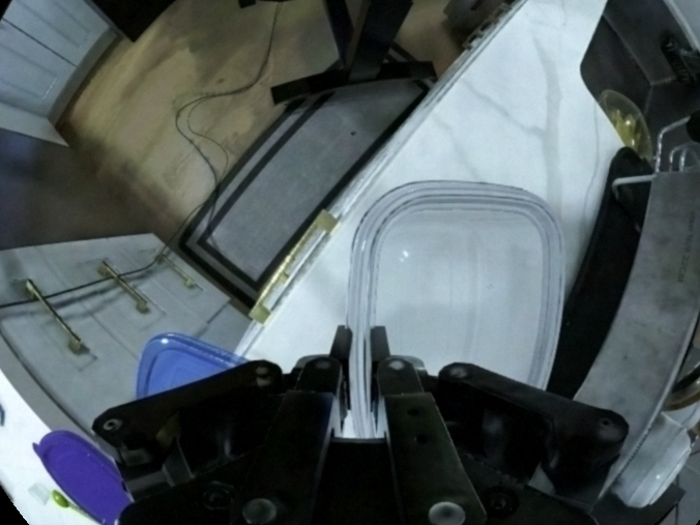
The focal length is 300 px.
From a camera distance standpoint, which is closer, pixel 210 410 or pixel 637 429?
pixel 210 410

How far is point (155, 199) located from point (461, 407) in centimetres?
128.7

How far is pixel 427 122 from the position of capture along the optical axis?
18.1 centimetres

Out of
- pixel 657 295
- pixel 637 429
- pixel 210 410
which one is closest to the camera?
pixel 210 410

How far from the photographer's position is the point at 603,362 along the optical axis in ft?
0.463

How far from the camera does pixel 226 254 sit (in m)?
1.078

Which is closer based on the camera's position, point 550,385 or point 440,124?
point 440,124

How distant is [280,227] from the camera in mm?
1089

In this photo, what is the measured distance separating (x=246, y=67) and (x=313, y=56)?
0.912 ft

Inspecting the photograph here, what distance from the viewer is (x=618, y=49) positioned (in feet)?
1.419

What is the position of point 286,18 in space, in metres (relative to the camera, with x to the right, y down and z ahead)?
(-0.292, -1.054, 0.967)

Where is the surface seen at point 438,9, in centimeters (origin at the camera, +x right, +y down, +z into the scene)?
(41.6, -121.8, 102.5)

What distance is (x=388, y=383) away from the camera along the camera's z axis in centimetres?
7.8

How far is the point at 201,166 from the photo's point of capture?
102.6 centimetres

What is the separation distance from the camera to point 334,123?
3.468 ft

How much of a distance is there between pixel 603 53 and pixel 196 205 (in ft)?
4.724

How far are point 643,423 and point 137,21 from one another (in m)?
1.789
